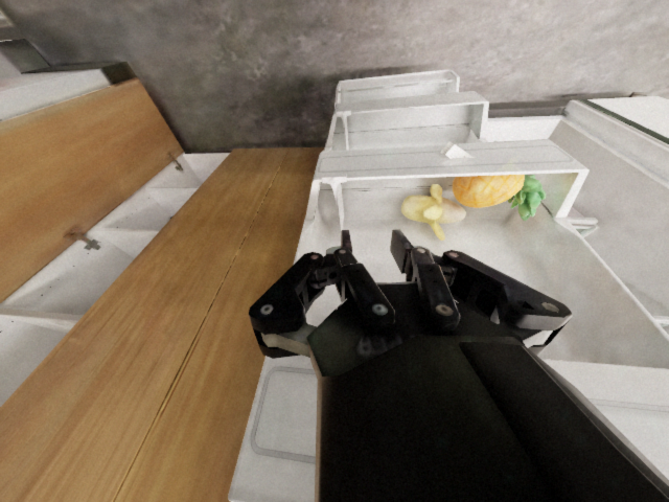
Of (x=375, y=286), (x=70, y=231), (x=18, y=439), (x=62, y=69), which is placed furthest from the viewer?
(x=62, y=69)

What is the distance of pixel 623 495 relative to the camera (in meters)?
0.02

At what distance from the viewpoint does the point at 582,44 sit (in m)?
0.79

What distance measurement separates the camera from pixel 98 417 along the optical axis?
41.3 cm

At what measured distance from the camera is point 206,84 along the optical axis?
1.01 metres

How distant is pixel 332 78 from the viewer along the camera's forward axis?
948mm

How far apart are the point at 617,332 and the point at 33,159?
1.53m

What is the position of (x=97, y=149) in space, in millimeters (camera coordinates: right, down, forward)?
(-1021, -439, 839)

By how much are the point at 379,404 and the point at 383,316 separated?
0.04 meters

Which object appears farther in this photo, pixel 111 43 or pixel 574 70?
pixel 111 43

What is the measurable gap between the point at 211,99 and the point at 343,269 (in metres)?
1.44

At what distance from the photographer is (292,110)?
1.07 metres

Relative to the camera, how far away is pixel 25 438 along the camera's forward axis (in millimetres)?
398

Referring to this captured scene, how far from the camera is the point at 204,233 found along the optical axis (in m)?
0.75

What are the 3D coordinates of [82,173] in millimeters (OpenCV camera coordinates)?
(-1031, -318, 795)

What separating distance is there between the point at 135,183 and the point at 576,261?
5.211 feet

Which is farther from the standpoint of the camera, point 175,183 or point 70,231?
point 175,183

